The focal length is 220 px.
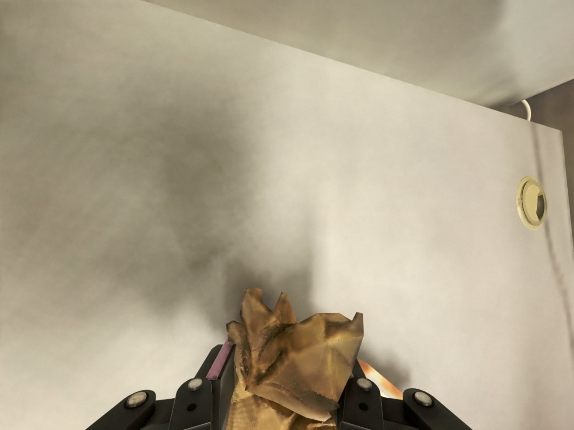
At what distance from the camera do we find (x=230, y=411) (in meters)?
0.12

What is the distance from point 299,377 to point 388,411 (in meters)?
0.03

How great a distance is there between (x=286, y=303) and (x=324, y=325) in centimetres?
2.2

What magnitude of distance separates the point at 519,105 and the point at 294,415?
0.61 meters

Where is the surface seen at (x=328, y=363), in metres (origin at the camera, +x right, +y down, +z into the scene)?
(0.016, 0.058, 0.084)

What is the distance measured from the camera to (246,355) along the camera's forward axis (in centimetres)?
11.1

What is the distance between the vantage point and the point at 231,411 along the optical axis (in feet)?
0.38

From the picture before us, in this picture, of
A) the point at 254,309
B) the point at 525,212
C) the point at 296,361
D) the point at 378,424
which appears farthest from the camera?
the point at 525,212

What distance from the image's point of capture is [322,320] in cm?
10.5

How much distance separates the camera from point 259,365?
9.7 centimetres

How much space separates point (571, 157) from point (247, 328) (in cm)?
55.4

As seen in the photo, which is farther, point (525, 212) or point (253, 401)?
point (525, 212)

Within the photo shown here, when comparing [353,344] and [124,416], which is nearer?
[124,416]

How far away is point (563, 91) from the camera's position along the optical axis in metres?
0.35

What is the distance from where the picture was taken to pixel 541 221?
0.948ft

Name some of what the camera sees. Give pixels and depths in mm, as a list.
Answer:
- brown crumpled paper bag (272, 367): 97 mm

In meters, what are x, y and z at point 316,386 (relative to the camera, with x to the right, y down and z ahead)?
(0.011, 0.063, 0.079)

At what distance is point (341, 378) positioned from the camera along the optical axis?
0.08 meters
